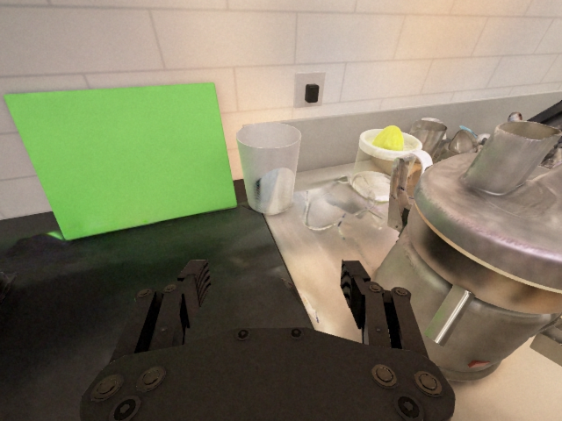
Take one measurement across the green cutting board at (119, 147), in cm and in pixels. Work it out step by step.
True size ≈ 29.9 cm
Opposite edges: (108, 88), (134, 226)
Apparent size = √((134 - 108)² + (226 - 88)²) = 140 px
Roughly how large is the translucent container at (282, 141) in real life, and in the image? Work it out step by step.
True size ≈ 23.0 cm
Opposite edges: (268, 122), (268, 213)
Apparent size = 213 - 122 = 91 px
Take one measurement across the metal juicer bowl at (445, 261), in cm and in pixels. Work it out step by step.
True size ≈ 9.1 cm
Opposite edges: (434, 342), (482, 264)
Apparent size = √((482 - 434)² + (342 - 264)²) = 92 px
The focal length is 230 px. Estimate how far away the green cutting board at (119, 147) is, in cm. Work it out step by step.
Depth = focal length · true size / apparent size = 230 · 29.9 / 140 = 49.1 cm
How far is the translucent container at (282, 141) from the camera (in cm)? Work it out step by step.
Depth = focal length · true size / apparent size = 230 · 23.0 / 91 = 58.1 cm
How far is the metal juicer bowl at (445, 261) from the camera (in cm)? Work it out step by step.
Depth = focal length · true size / apparent size = 230 · 9.1 / 92 = 22.8 cm
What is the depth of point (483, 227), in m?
0.208
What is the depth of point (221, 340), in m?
0.071
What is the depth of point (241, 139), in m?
0.561
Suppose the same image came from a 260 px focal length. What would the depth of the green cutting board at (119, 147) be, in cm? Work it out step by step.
Depth = focal length · true size / apparent size = 260 · 29.9 / 140 = 55.5 cm
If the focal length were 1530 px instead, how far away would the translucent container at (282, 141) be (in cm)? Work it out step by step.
Depth = focal length · true size / apparent size = 1530 · 23.0 / 91 = 386.7 cm
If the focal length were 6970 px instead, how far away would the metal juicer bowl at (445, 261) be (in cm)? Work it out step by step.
Depth = focal length · true size / apparent size = 6970 · 9.1 / 92 = 689.4 cm
